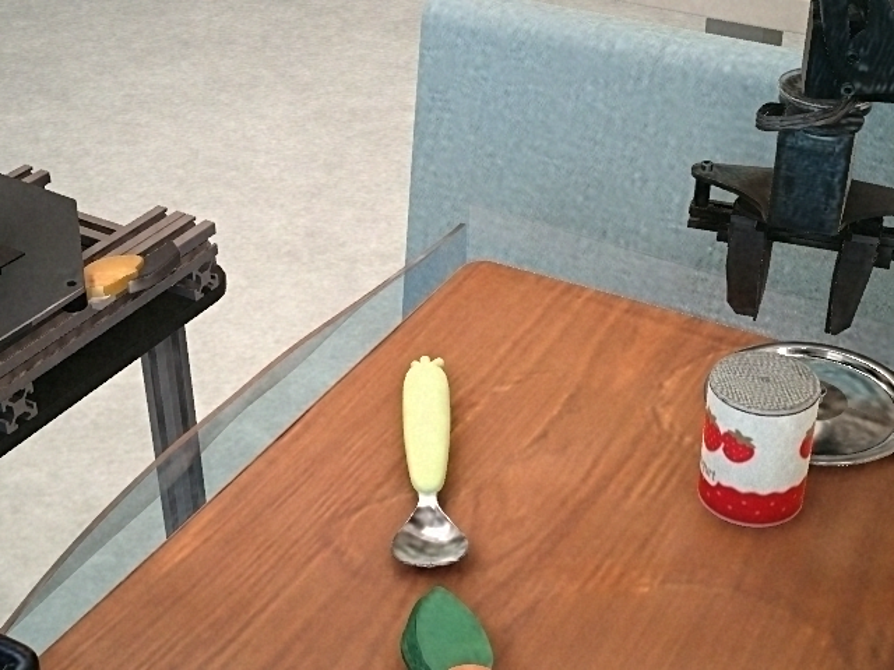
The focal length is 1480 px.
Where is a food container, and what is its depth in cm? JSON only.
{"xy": [755, 398], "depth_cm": 59.8}
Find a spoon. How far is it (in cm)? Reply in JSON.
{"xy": [436, 532], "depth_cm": 62.0}
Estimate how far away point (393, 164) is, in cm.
246.3
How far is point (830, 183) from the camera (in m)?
0.587
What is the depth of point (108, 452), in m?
1.806
